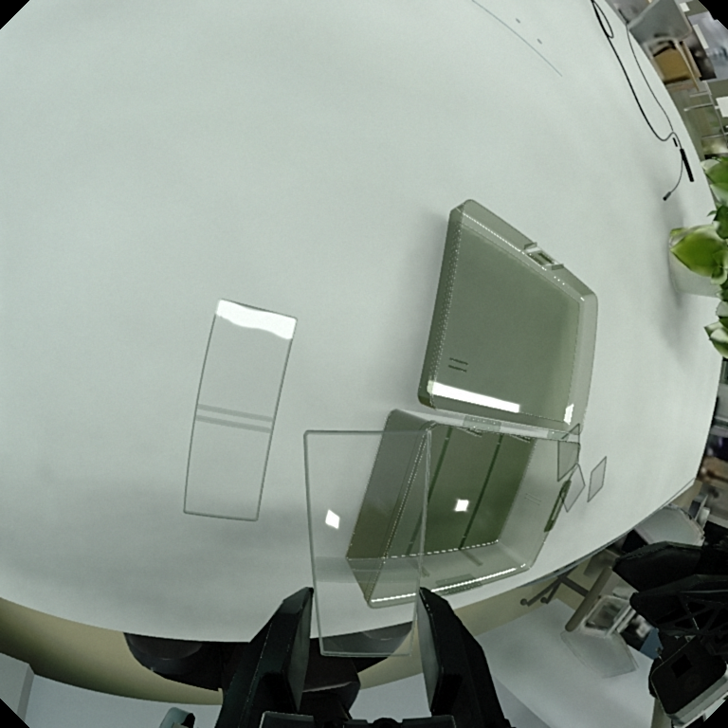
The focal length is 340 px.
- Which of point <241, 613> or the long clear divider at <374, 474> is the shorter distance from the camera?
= long clear divider at <374, 474>
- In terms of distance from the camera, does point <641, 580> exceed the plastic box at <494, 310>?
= no
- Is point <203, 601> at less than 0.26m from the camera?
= yes
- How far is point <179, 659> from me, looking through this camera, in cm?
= 18.6
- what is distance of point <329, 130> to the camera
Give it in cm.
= 15.6
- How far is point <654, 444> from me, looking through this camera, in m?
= 0.457
